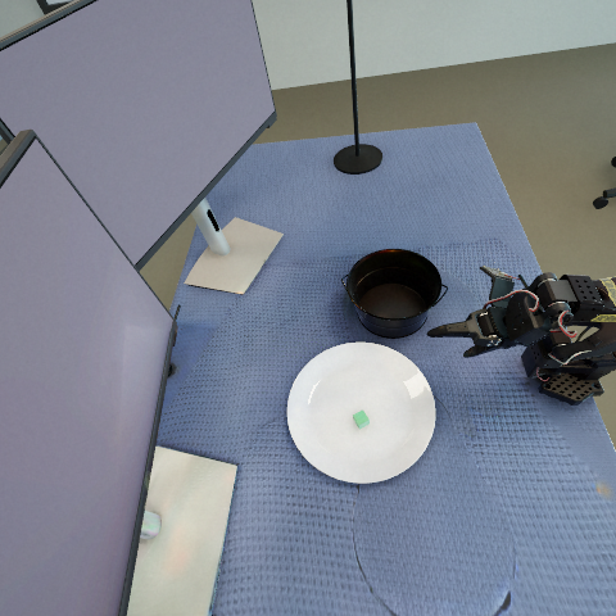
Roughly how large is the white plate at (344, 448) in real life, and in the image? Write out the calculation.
Actual size ≈ 24.2 cm
Edge pixels: (287, 413), (434, 413)
Size in the image = 434 − 287 = 147 px
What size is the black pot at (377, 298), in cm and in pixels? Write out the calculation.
Actual size ≈ 17.5 cm
Edge pixels: (360, 323), (425, 258)
Size in the image = √((425 − 360)² + (323 − 258)²) = 92 px
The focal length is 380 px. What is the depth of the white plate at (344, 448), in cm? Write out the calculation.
Depth = focal length × actual size / size in the image = 380 × 24.2 / 147 = 62.6 cm
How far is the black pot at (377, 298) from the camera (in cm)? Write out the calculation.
Depth = focal length × actual size / size in the image = 380 × 17.5 / 92 = 72.3 cm
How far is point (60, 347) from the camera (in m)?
0.35
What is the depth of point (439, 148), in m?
1.07
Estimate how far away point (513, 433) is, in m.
0.59
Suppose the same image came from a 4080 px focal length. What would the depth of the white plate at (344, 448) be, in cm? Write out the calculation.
Depth = focal length × actual size / size in the image = 4080 × 24.2 / 147 = 671.7 cm
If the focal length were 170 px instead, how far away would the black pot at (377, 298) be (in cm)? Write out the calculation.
Depth = focal length × actual size / size in the image = 170 × 17.5 / 92 = 32.3 cm
